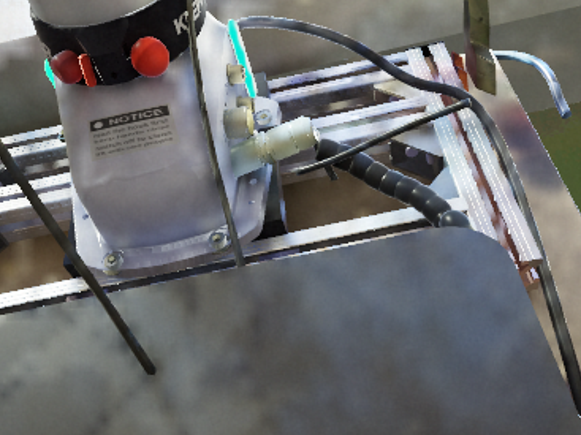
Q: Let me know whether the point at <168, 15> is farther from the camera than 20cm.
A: yes
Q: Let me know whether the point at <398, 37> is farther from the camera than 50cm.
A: yes
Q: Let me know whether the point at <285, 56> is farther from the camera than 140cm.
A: no
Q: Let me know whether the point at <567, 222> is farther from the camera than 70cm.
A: no
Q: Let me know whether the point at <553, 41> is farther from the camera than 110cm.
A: yes
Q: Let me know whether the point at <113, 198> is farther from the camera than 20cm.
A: yes
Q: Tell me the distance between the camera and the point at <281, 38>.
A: 80.5cm
